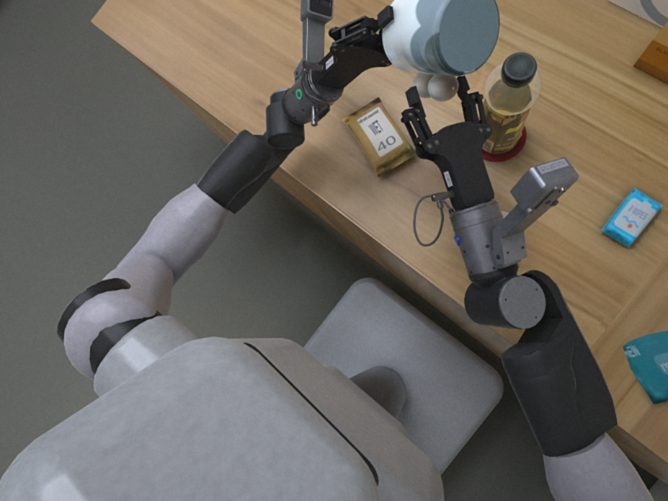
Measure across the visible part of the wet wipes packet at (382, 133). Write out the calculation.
Real span ≈ 7.2 cm
Edge pixels: (361, 147), (397, 125)
Span in pixels = sqrt((397 - 361)^2 + (147 - 125)^2) = 42 px
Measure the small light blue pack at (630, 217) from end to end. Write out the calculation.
Real span ≈ 7.9 cm
Edge pixels: (614, 238), (648, 196)
Span in pixels = sqrt((648 - 614)^2 + (238 - 196)^2) = 54 px
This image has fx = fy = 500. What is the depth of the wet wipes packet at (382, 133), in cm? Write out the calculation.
Distance = focal length * real span / span in pixels = 500 * 7.2 / 42 = 85.7 cm
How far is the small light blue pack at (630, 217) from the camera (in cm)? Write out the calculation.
Distance = focal length * real span / span in pixels = 500 * 7.9 / 54 = 73.1 cm
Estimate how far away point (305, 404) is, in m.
0.262
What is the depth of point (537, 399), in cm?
55.1
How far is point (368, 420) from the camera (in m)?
0.476
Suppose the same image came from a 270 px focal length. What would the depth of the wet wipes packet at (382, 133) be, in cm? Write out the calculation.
Distance = focal length * real span / span in pixels = 270 * 7.2 / 42 = 46.3 cm
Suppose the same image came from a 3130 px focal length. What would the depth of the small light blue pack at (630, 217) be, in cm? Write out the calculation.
Distance = focal length * real span / span in pixels = 3130 * 7.9 / 54 = 457.9 cm
